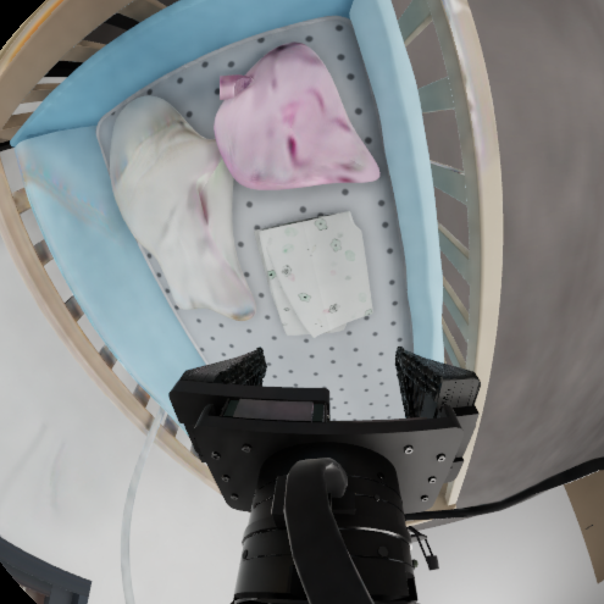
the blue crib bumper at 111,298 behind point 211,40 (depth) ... 11.9 centimetres
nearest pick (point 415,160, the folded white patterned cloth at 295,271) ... point 415,160
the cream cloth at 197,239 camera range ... 37.3 centimetres
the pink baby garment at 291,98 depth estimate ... 26.7 centimetres
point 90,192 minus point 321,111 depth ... 4.3 centimetres
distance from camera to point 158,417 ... 42.2 centimetres
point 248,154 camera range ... 29.9 centimetres
